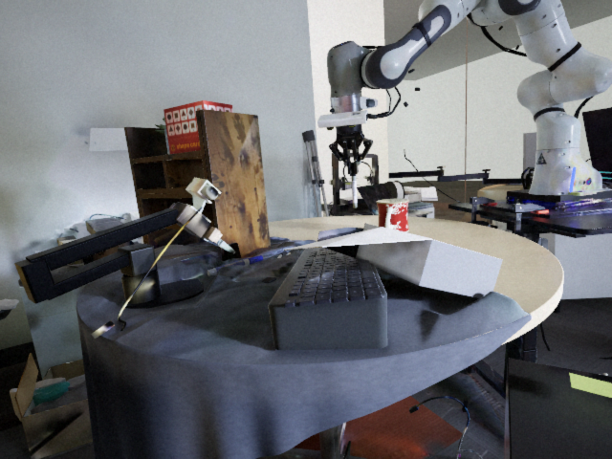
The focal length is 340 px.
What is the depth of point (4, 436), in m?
1.32
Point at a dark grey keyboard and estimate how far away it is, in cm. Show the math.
Position in the image: (338, 313)
Edges: (272, 298), (387, 298)
Size in the image = 387 - 272 = 115 px
Physical size: about 13.8 cm
Depth = focal length * physical size / size in the image = 340 * 13.8 / 115 = 40.8 cm
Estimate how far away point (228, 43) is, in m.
2.19
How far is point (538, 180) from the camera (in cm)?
108.3
